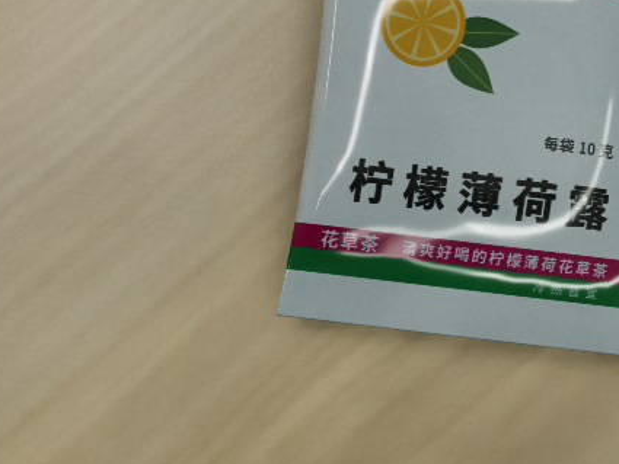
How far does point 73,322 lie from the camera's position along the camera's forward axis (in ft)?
0.56

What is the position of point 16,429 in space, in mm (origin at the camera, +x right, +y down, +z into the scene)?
(-49, 34, 171)

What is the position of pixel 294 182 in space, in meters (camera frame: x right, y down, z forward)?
(-0.002, -0.009, 0.168)

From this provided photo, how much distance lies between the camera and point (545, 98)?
6.07 inches

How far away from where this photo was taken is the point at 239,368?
168 millimetres

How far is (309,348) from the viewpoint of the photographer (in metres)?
0.17

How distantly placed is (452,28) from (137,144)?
5.7 centimetres

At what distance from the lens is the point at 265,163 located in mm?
168

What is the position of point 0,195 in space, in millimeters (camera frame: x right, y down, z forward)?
(-53, -6, 172)

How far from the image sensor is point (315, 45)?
168 mm

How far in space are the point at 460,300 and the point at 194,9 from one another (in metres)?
0.07

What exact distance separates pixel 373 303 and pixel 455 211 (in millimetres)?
21

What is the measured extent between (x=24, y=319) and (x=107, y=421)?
0.074 ft

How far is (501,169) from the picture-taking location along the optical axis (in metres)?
0.15

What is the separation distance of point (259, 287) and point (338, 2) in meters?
0.05

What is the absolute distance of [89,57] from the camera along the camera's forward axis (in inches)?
6.72

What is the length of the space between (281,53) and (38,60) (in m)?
0.04

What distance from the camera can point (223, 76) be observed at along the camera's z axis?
0.554ft
